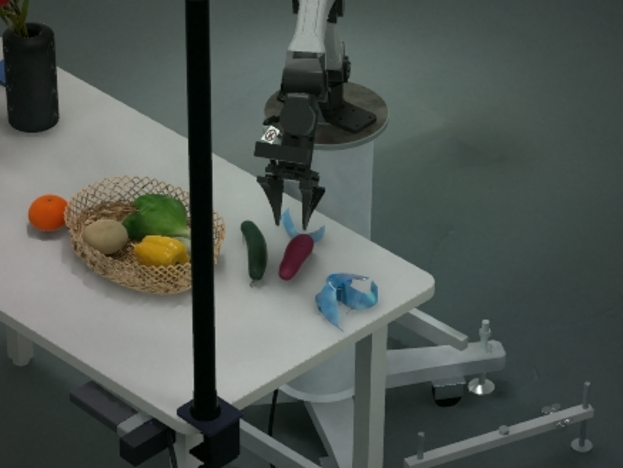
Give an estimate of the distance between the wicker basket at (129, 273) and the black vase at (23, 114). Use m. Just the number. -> 0.56
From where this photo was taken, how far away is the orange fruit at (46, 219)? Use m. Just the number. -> 4.14
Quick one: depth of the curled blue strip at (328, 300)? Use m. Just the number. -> 3.97
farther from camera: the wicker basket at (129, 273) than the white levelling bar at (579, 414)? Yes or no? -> no
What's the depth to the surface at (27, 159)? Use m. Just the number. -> 4.36
